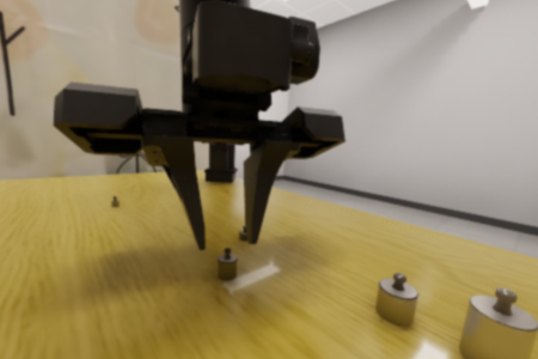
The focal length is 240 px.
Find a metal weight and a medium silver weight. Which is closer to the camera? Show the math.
Metal weight: pixel (226, 267), depth: about 16.8 cm
Medium silver weight: pixel (399, 303), depth: about 13.3 cm
Depths: 13.3 < 16.8
Answer: medium silver weight
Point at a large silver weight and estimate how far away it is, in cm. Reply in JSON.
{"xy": [502, 347], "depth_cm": 10.4}
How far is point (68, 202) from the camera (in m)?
0.329
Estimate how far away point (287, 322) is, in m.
0.134
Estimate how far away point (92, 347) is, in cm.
11.2
